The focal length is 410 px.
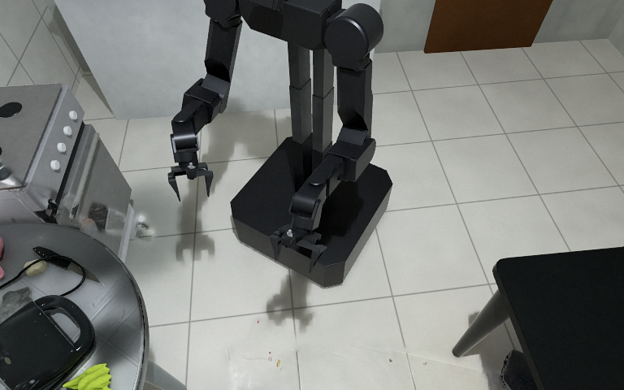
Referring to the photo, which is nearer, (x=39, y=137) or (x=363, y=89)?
(x=363, y=89)

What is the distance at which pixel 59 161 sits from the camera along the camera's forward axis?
4.619ft

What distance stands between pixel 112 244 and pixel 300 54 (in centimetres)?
112.9

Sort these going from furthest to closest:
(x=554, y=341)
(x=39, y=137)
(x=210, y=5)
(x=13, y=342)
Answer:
(x=39, y=137)
(x=210, y=5)
(x=554, y=341)
(x=13, y=342)

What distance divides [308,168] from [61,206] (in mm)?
949

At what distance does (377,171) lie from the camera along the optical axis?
2015mm

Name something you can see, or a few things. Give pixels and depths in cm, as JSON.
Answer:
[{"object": "black sandwich grill", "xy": [23, 349], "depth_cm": 98.4}, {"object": "black handled knife", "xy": [71, 266], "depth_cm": 120.2}, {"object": "lime green cloth", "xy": [88, 379], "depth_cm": 99.2}]

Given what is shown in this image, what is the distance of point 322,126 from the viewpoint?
1501 millimetres

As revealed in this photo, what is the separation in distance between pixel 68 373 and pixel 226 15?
1.013 meters

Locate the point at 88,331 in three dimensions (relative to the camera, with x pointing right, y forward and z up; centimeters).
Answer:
(-55.8, 102.8, -34.2)

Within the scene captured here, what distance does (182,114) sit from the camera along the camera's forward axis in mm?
1232

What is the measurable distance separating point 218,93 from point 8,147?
670 millimetres

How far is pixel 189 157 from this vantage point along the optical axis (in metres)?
1.179

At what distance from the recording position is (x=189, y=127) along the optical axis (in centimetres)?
119.5

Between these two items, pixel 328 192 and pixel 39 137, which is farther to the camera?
pixel 39 137

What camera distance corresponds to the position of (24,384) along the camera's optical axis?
0.938 meters

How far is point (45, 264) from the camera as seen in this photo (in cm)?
120.1

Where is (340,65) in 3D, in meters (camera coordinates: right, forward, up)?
(0.073, 1.072, 0.337)
